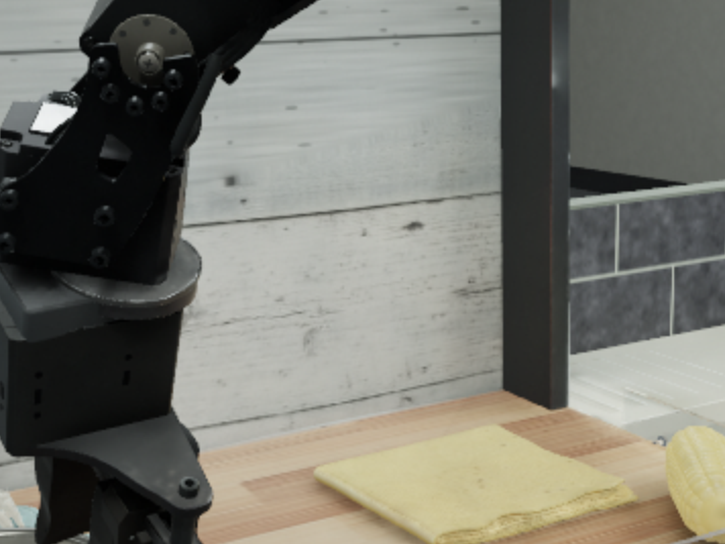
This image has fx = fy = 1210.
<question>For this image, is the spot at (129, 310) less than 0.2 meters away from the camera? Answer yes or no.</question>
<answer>no</answer>
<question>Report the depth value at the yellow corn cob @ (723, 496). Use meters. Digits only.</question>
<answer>0.485</answer>
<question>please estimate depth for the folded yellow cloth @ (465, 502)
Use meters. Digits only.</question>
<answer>0.536</answer>
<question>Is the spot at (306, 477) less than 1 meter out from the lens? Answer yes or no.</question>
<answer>yes</answer>
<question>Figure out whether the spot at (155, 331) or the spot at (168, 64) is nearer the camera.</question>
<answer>spot at (168, 64)</answer>
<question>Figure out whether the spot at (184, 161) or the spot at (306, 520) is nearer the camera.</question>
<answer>spot at (184, 161)</answer>
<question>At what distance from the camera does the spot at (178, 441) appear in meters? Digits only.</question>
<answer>0.330</answer>
